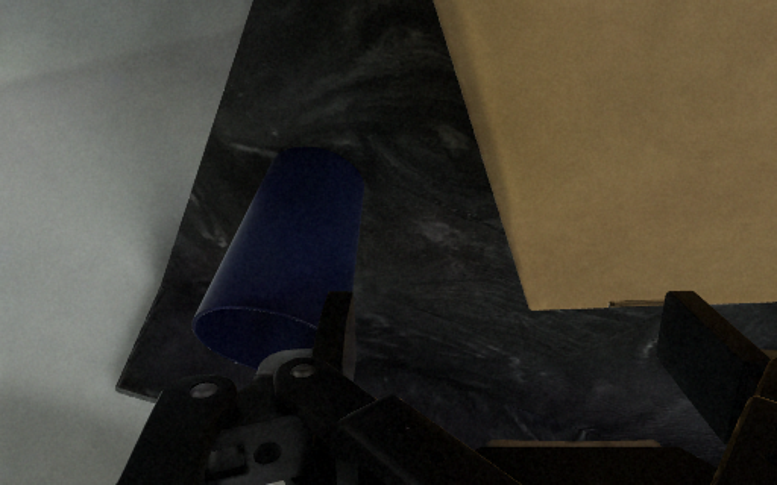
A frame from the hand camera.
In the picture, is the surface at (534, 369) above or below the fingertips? below
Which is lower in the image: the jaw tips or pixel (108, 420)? pixel (108, 420)
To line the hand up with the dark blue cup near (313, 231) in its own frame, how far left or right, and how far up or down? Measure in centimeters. left: 7.6 centimeters; down: 2.1 centimeters
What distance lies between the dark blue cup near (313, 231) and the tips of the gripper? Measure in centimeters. approximately 15.0 centimeters
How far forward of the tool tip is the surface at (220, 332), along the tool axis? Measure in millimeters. approximately 125 millimeters
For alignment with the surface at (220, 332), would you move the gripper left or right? left
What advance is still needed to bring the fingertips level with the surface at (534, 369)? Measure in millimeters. approximately 319 millimeters
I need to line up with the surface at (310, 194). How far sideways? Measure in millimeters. left: 80 millimeters
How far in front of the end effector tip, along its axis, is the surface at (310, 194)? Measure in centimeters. approximately 14.7 centimeters
